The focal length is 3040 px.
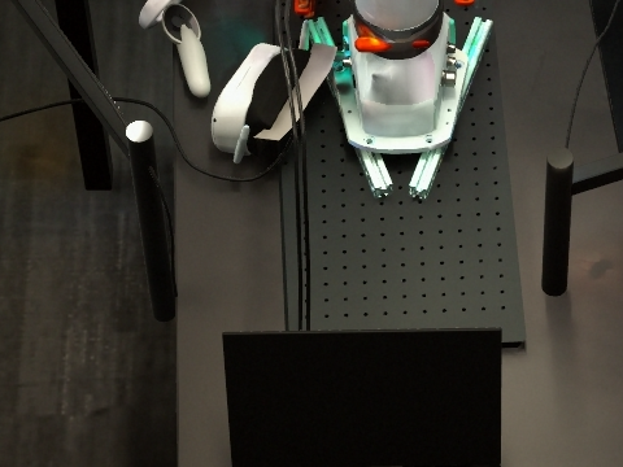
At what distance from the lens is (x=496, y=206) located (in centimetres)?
406.3

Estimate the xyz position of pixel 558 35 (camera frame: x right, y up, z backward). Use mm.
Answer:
(346, 277, -4247)

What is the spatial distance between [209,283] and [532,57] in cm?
57.6

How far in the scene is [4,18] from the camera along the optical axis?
5245 millimetres

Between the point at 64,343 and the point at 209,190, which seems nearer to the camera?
the point at 209,190

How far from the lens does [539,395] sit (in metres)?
3.912

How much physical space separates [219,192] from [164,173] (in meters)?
0.936

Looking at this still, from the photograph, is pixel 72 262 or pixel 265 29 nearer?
pixel 265 29

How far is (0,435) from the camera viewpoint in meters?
4.758

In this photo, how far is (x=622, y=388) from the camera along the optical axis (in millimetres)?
3913

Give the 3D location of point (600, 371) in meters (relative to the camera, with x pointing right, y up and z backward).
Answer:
(0.374, -0.179, -3.929)

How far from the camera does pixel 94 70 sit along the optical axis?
15.633 ft

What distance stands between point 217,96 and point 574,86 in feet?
1.620

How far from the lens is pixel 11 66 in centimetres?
518.4

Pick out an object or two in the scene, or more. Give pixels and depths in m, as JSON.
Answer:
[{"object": "controller", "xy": [183, 36], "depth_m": 4.221}]

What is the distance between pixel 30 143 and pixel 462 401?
4.999ft

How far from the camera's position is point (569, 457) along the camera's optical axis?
3857mm

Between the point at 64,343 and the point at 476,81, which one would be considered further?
the point at 64,343
